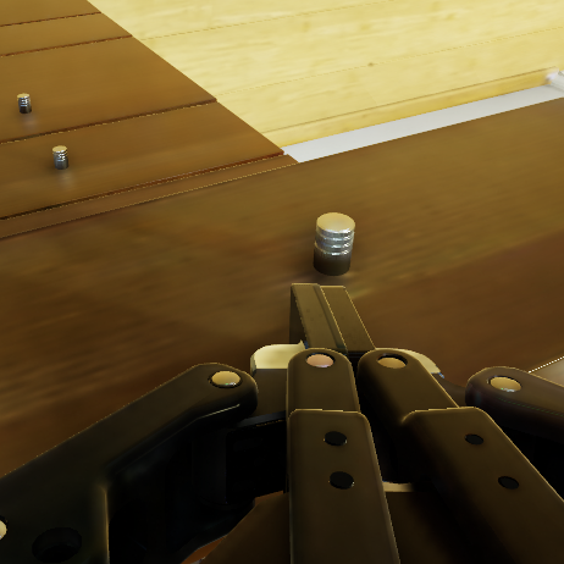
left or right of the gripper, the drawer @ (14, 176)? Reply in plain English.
With respect to the fingers, the drawer @ (14, 176) is located on the left.

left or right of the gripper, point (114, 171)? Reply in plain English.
With respect to the fingers, point (114, 171) is located on the left.

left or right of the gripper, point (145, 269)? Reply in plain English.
With respect to the fingers, point (145, 269) is located on the left.

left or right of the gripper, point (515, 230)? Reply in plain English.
With respect to the fingers, point (515, 230) is located on the right.

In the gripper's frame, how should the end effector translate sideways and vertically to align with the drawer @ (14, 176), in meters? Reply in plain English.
In the gripper frame, pointing the fingers straight at the drawer @ (14, 176) calls for a shift of 0.178 meters left and 0.041 meters down.

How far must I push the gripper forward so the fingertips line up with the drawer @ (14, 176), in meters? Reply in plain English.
The along-axis distance from the fingertips to the drawer @ (14, 176) works out to 0.366 meters.

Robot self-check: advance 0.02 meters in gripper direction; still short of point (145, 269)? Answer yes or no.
Yes.

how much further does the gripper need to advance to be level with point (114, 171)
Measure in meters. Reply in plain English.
Ignoring sideways offset, point (114, 171) is ahead of the fingertips along the gripper's axis by 0.373 meters.

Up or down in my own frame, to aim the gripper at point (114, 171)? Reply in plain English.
In the end effector's frame, the vertical direction toward point (114, 171) is down.

